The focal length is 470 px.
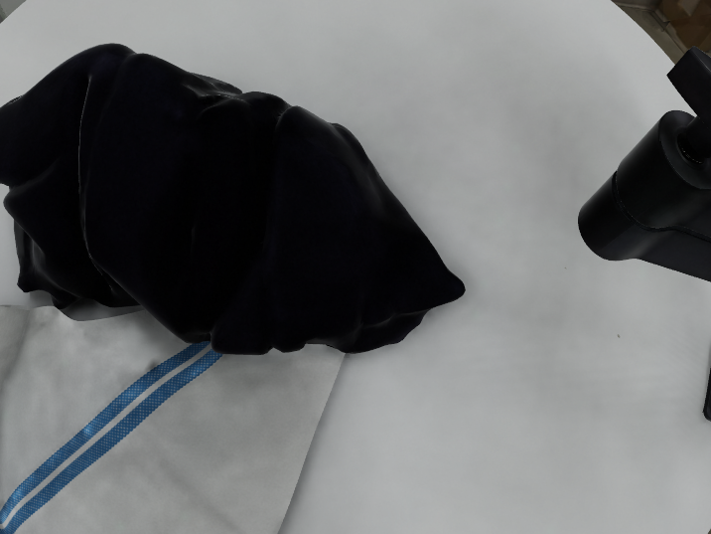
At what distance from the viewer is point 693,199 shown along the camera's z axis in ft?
0.332

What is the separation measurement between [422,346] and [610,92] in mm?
329

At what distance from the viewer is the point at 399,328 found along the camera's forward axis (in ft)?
0.934

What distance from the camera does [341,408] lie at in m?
0.280

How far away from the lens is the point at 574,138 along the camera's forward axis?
372 mm

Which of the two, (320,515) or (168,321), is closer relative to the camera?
(168,321)

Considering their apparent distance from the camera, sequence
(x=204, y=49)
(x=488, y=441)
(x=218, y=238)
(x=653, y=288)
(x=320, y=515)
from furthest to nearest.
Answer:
1. (x=204, y=49)
2. (x=653, y=288)
3. (x=488, y=441)
4. (x=320, y=515)
5. (x=218, y=238)

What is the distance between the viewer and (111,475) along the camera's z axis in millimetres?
226

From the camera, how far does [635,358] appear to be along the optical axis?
0.995 ft

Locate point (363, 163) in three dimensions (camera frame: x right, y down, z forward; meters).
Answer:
(0.006, -0.068, 0.299)

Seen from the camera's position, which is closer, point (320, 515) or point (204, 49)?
point (320, 515)

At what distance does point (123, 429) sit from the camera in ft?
0.759

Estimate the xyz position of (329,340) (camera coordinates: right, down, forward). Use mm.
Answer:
(-14, 39, 243)

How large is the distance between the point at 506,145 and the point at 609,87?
16.5 cm

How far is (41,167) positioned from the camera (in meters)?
0.220

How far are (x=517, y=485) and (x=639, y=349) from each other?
0.463 feet

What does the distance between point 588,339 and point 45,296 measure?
0.396 m

